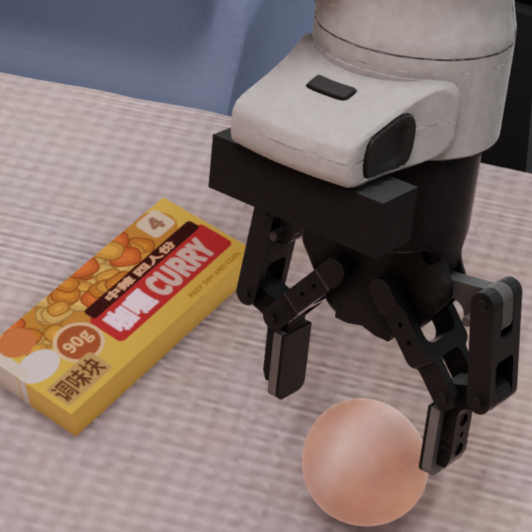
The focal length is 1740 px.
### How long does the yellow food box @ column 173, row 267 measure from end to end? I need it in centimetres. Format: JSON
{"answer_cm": 15}

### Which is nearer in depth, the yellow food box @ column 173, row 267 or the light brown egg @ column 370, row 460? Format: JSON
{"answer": "light brown egg"}

